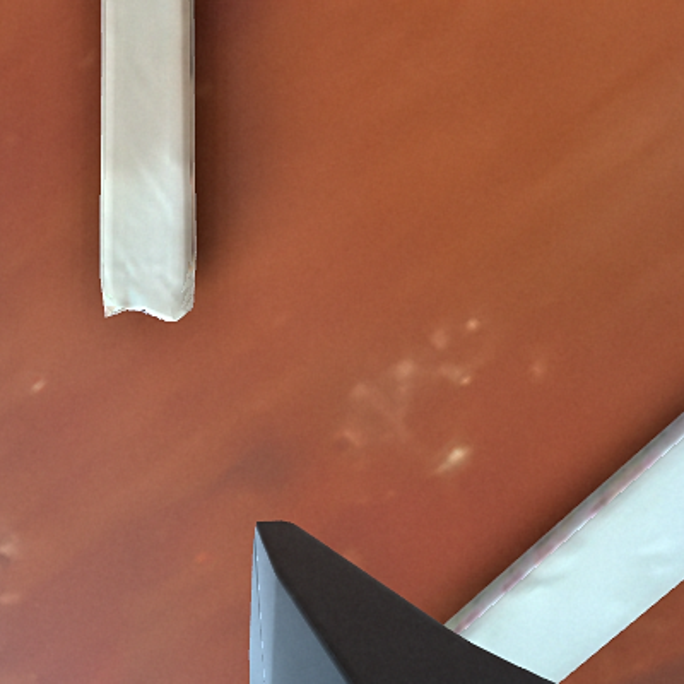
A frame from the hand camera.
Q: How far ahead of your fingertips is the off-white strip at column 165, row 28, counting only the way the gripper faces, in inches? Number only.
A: 1.7
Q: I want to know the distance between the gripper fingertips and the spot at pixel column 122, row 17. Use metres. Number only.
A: 0.056
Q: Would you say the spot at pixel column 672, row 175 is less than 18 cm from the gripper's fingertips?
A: Yes.
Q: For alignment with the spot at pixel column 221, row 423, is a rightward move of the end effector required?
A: Yes.
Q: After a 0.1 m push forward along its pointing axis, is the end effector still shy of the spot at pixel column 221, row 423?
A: No.
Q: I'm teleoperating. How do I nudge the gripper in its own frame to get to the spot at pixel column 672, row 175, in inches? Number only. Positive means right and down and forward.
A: [2.4, -0.8, 1.9]
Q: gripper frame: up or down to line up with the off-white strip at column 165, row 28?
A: up
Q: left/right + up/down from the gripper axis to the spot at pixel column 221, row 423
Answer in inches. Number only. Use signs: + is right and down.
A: [0.6, 0.4]
